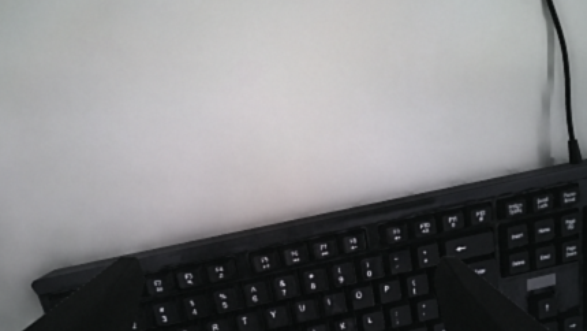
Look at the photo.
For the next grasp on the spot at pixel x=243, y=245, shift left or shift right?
Left.
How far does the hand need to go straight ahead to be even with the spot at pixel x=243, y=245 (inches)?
3.5 in.
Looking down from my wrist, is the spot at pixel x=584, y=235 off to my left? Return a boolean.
False
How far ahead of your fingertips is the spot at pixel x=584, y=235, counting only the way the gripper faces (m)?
0.111 m.
